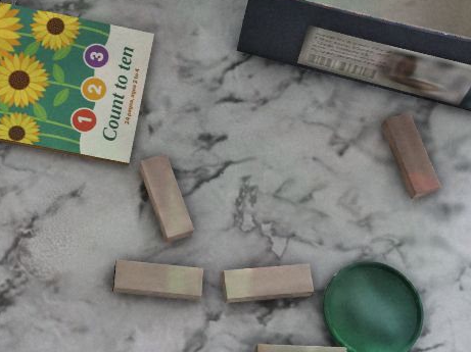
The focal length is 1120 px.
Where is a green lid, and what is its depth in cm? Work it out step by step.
Position in the image: (364, 322)
Opposite edges: (321, 306), (422, 306)
Size in the image = 422 - 321 = 101 px
Physical size ≈ 8.8 cm
Depth = focal length × physical size / size in the image = 1120 × 8.8 / 101 = 97.6 cm
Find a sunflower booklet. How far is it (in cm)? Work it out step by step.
Position in the image: (46, 82)
Opposite edges: (24, 145), (50, 12)
Size in the image = √((50 - 24)² + (145 - 12)²) = 136 px
Physical size ≈ 13.0 cm
Depth = focal length × physical size / size in the image = 1120 × 13.0 / 136 = 107.1 cm
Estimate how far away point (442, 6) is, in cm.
108.3
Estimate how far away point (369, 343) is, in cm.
95.2
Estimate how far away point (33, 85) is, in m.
1.026
